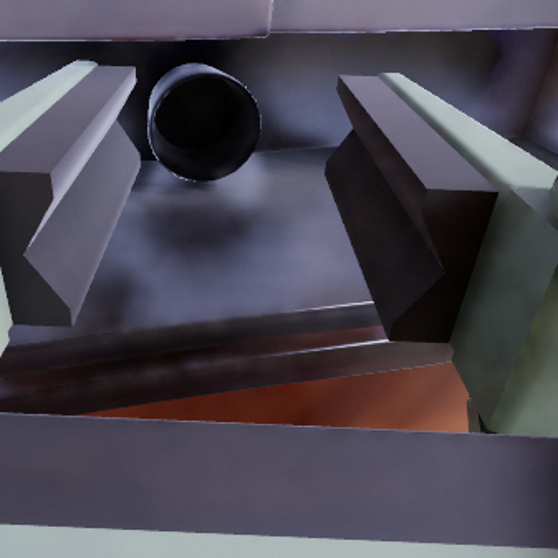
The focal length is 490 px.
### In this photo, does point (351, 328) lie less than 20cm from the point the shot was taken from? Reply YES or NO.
YES

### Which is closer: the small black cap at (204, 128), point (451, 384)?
Going with the small black cap at (204, 128).

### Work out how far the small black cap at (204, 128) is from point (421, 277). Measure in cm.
My estimate is 9.0cm.

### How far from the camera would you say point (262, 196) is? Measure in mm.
124mm.

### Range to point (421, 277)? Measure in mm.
About 62mm.

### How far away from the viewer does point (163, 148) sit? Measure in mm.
Point (163, 148) sits about 123mm away.

